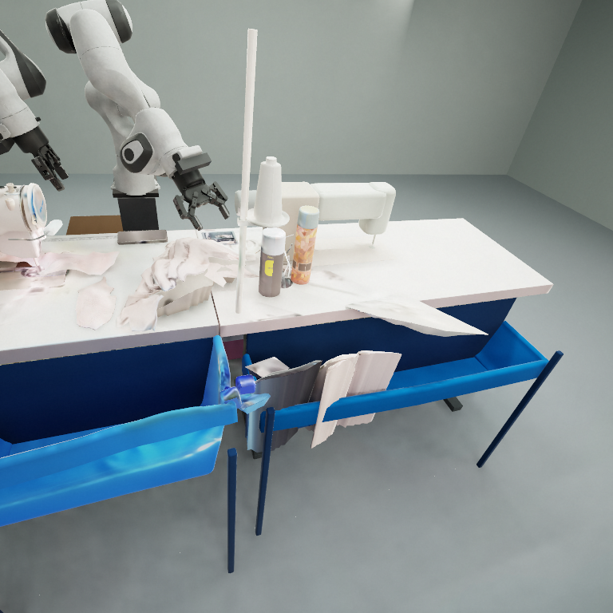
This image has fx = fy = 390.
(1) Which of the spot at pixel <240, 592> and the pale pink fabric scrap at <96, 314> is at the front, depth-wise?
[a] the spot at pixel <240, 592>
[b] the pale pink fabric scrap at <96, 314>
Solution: [b] the pale pink fabric scrap at <96, 314>
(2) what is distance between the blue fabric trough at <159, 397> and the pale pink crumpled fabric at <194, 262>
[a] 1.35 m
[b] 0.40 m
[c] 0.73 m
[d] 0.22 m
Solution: [b] 0.40 m
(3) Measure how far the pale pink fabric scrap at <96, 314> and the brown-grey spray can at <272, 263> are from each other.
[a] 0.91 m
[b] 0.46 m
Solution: [b] 0.46 m
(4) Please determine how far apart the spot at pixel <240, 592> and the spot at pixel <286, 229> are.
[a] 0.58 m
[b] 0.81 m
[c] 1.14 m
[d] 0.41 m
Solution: [c] 1.14 m
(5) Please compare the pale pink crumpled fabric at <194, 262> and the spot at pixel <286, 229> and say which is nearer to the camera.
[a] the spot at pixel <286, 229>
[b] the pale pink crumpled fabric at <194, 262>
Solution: [b] the pale pink crumpled fabric at <194, 262>
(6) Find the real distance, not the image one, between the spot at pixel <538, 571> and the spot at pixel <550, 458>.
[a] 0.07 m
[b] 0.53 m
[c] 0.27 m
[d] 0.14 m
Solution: [b] 0.53 m
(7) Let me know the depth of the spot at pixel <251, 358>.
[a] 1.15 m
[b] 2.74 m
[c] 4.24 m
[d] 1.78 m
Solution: [a] 1.15 m
